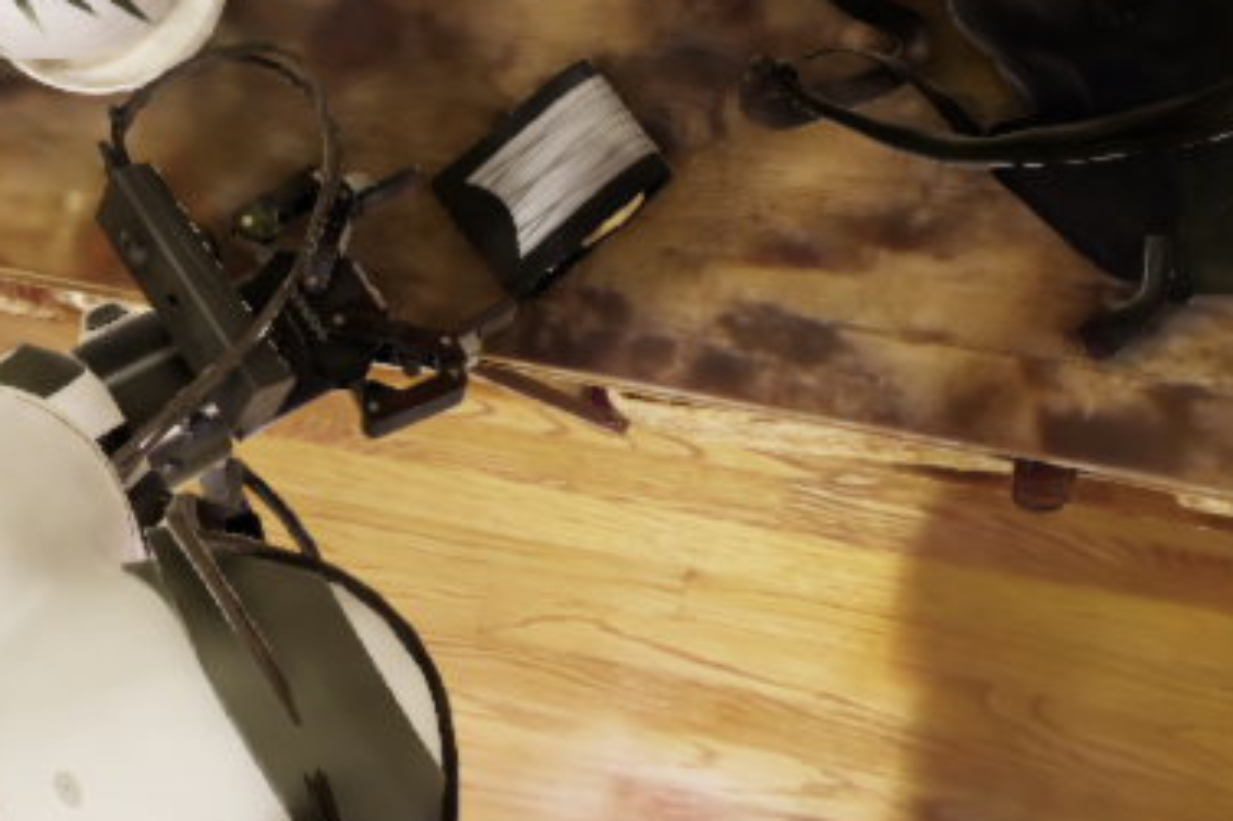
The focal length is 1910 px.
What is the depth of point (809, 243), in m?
1.049
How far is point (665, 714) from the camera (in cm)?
184.2
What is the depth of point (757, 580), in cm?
182.6
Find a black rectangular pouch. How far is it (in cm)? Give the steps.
Location: (570, 197)
Edges: (471, 248), (630, 115)
Span in the image = √((630 − 471)² + (248 − 115)²) = 207 px
Actual span ≈ 11.4 cm
Depth = focal length × actual span ÷ span in the image = 1910 × 11.4 ÷ 207 = 105.2 cm
